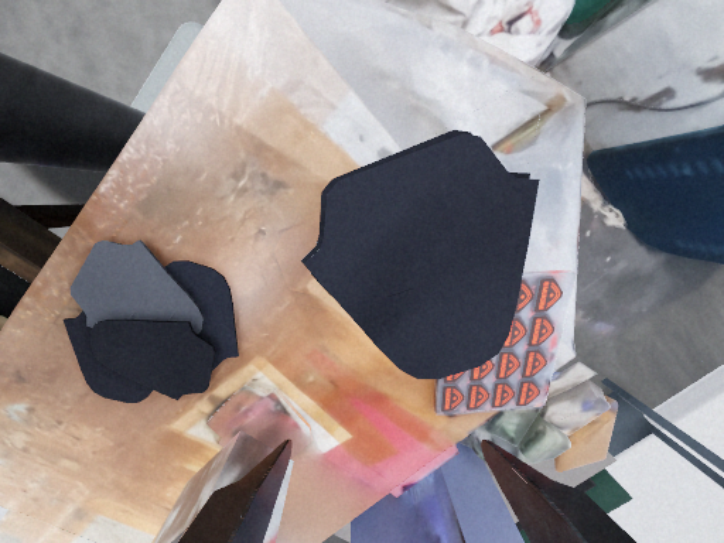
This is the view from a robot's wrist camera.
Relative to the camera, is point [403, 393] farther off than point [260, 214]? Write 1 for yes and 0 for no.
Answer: 1
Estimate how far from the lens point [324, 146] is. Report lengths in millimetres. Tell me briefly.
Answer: 206 millimeters, roughly.
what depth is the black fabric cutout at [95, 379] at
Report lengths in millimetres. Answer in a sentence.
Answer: Its depth is about 262 millimeters.
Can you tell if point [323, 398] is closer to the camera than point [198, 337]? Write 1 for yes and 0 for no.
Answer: 0
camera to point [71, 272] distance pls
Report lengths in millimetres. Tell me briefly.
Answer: Close to 229 millimeters.
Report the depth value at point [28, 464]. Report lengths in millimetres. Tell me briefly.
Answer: About 298 millimeters.
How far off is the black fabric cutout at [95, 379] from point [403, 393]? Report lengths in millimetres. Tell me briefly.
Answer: Just about 351 millimeters.
